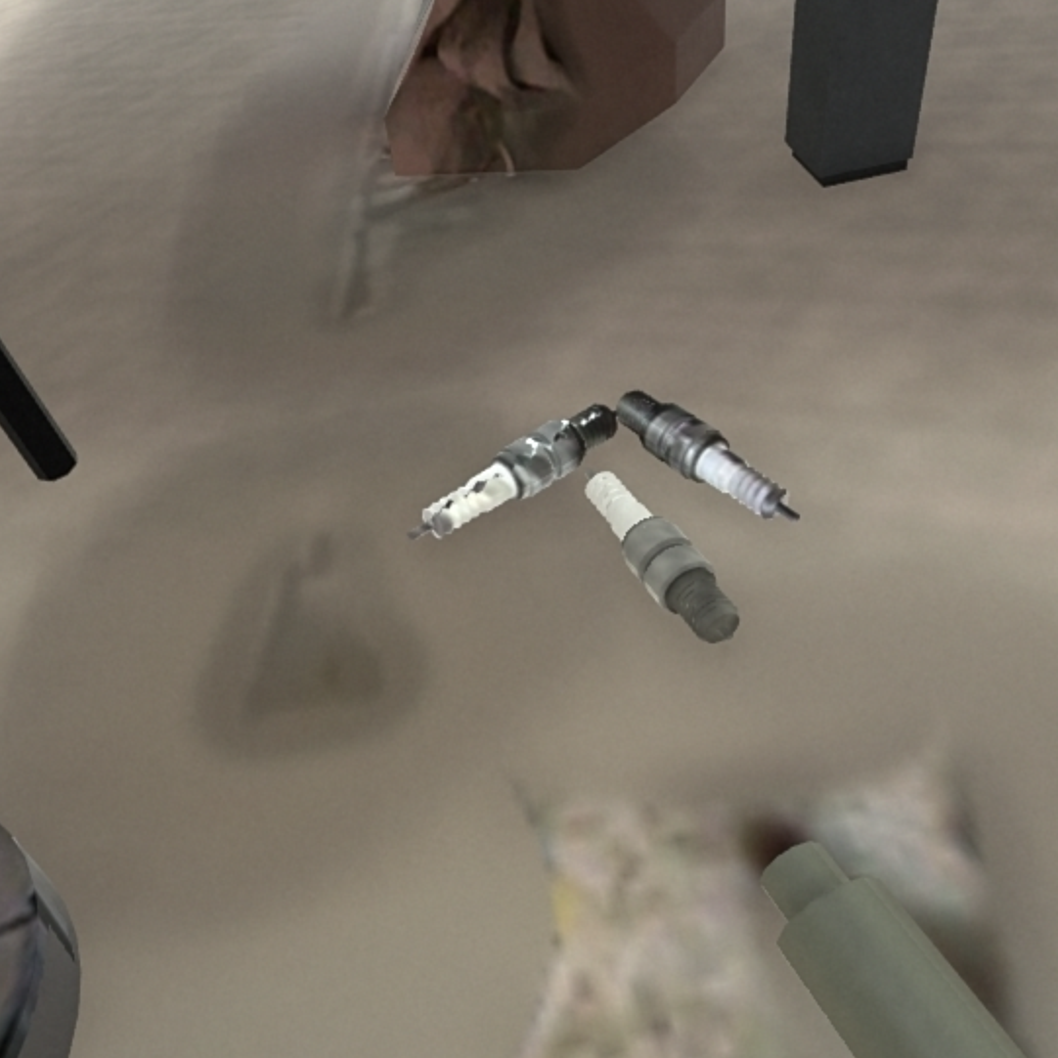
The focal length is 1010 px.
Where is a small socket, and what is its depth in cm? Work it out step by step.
Pixel: (859, 933)
Endpoints: (847, 1048), (956, 972)
Span in the image = √((956 - 847)² + (1048 - 972)²) = 133 px
Physical span ≈ 2.5 cm
Distance from the camera = focal length × physical span / span in the image = 1010 × 2.5 / 133 = 19.0 cm
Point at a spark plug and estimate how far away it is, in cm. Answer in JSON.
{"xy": [695, 456], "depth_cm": 32.1}
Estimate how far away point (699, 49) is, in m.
0.561
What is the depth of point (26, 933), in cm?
22.9
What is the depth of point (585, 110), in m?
0.498
